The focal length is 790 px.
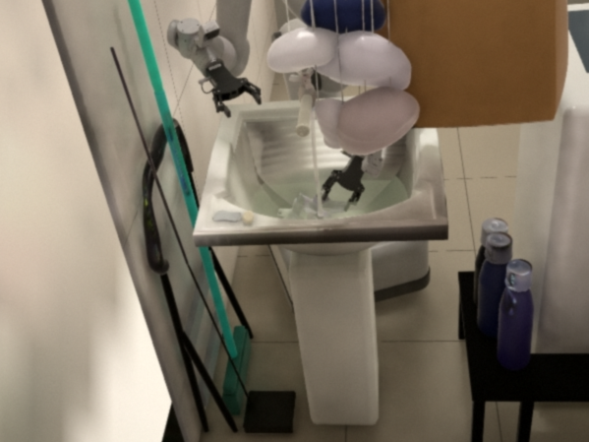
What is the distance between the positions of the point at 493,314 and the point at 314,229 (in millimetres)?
675

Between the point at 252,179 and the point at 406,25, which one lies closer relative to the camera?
the point at 406,25

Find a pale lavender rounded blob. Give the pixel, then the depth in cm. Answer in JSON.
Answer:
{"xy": [370, 54], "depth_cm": 152.1}

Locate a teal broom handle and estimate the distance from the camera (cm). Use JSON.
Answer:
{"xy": [133, 1], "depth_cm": 174.1}

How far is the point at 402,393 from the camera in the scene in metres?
2.410

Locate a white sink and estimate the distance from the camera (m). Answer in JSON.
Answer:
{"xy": [256, 138], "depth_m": 2.128}

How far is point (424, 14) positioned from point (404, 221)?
0.436 meters

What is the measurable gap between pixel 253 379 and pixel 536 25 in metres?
1.476

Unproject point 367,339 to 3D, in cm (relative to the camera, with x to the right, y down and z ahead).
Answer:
(19.2, 31.2, 208.8)

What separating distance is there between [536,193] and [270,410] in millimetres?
991

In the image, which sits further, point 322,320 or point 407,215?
point 322,320

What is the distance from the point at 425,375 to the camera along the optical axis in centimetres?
245.4

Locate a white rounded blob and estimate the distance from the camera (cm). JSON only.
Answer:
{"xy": [300, 54], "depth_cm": 152.2}

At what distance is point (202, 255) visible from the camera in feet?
7.170

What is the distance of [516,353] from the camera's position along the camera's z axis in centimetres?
204.5

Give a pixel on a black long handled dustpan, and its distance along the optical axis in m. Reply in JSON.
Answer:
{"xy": [274, 415], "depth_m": 2.344}

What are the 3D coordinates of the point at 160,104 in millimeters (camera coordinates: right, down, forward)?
(-325, -282, 1898)

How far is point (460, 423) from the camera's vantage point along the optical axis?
2.303 meters

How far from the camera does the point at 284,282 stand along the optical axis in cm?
266.9

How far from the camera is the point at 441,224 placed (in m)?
1.685

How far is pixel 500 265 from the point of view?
2.039 meters

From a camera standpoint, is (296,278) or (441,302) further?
(441,302)
